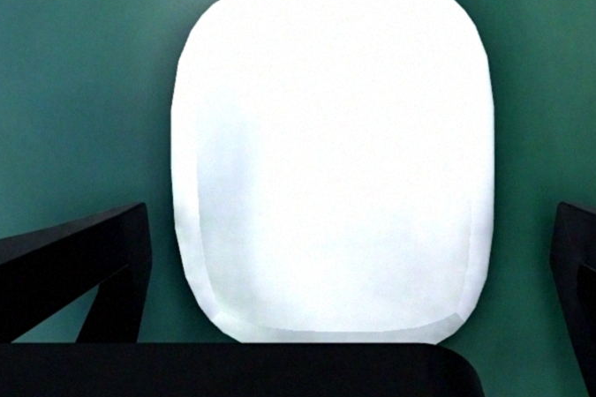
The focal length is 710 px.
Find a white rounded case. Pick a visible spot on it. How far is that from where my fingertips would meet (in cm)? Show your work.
Where the fingertips would meet: pixel (351, 230), depth ≈ 14.2 cm
White rounded case: pixel (366, 204), depth ≈ 13.8 cm
Ahead = object depth − fingertip depth = 13.8 − 14.2 = -0.4 cm
Right of the fingertips ≈ 0.3 cm
Down from the fingertips ≈ -0.6 cm
Straight-line distance = √(ahead² + right² + down²) = √((-0.4)² + 0.3² + (-0.6)²) = 0.8 cm
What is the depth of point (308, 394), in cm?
5.5
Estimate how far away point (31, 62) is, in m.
0.16
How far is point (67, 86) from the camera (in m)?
0.16
